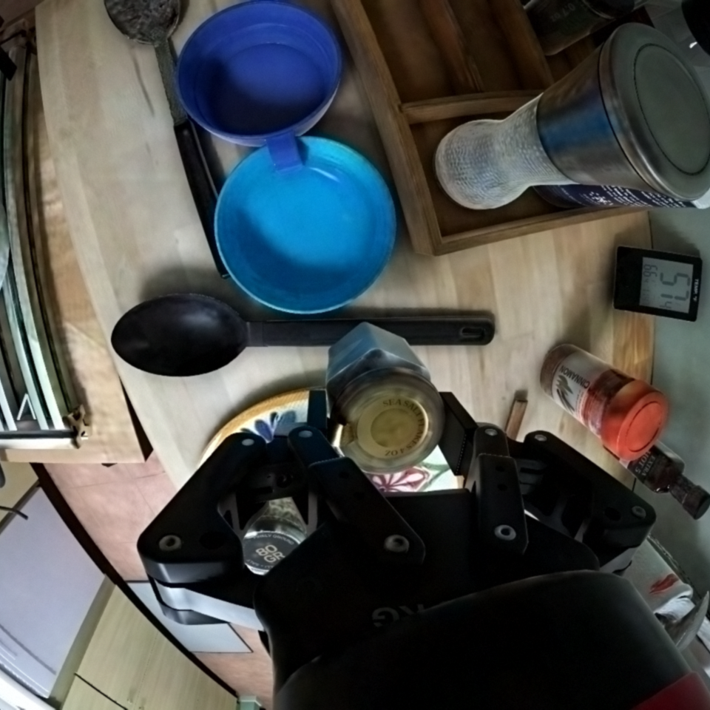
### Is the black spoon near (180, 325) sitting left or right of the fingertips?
To reach the black spoon near (180, 325), the hand has to go left.

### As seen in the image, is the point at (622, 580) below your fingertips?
Yes.

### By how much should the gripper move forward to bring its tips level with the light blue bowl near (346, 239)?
The along-axis distance from the fingertips to the light blue bowl near (346, 239) works out to 125 mm.

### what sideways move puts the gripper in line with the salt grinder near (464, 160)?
The lateral move that lines the hand up with the salt grinder near (464, 160) is 62 mm to the right.

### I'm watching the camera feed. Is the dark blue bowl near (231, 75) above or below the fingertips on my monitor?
The dark blue bowl near (231, 75) appears above the fingertips in the image.

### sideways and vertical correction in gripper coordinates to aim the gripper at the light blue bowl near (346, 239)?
The alignment correction needed for the light blue bowl near (346, 239) in gripper coordinates is 6 mm to the left and 73 mm up.

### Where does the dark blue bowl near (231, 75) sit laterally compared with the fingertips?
The lateral move that lines the hand up with the dark blue bowl near (231, 75) is 92 mm to the left.

